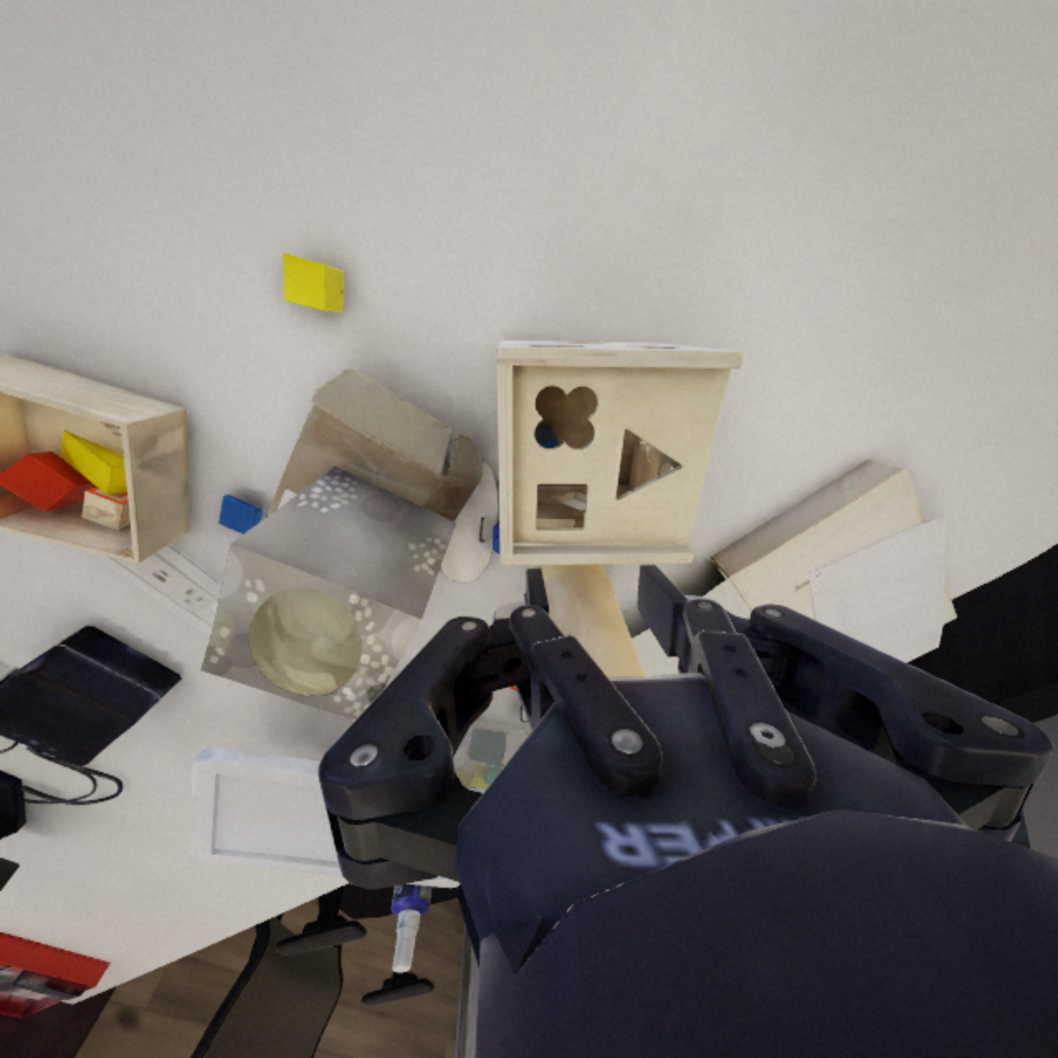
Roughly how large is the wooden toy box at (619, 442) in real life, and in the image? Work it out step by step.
Real size ≈ 14.1 cm
Endpoints: (619, 342), (619, 563)
Apparent size = 563 - 342 = 221 px
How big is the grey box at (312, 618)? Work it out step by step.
Real size ≈ 16.7 cm
Endpoints: (284, 697), (363, 479)
Apparent size = sqrt((363 - 284)^2 + (697 - 479)^2) = 232 px
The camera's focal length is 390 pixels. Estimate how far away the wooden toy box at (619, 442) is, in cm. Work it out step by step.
Depth = focal length * real size / apparent size = 390 * 14.1 / 221 = 24.9 cm
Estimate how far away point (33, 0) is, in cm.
23.6
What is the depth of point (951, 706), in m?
0.079
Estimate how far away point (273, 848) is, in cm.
46.9
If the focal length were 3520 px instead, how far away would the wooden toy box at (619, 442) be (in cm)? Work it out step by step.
Depth = focal length * real size / apparent size = 3520 * 14.1 / 221 = 224.6 cm
